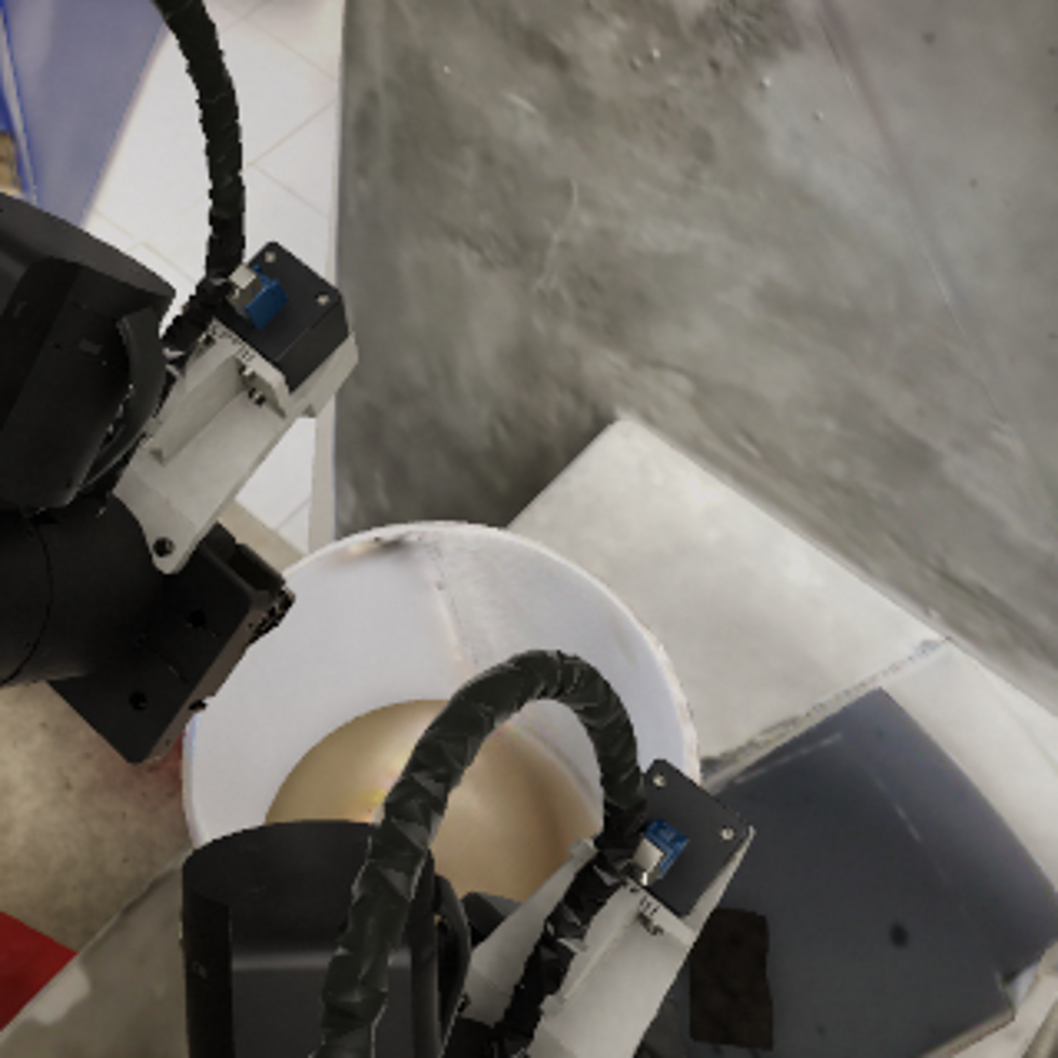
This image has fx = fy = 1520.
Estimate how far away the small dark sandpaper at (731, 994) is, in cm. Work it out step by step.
Physical size ~ 5.8 cm
Edge pixels: (731, 908), (731, 1044)
Size in the image = 1044 - 908 = 136 px
Depth = focal length * physical size / size in the image = 1520 * 5.8 / 136 = 64.8 cm
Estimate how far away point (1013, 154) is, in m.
0.586
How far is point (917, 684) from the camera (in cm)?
77.3
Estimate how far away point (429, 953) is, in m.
0.333
